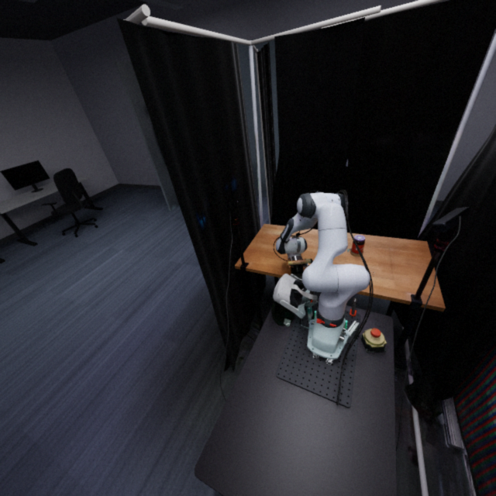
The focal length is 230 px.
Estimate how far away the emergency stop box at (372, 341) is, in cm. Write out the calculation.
Actual size ≈ 9.7 cm
Edge pixels: (363, 345), (384, 337)
Size in the image = √((384 − 363)² + (345 − 337)²) = 22 px
Distance = focal length × actual size / size in the image = 230 × 9.7 / 22 = 101.4 cm
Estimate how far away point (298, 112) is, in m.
1.59
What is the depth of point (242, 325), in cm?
202.1
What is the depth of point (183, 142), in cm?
100.9
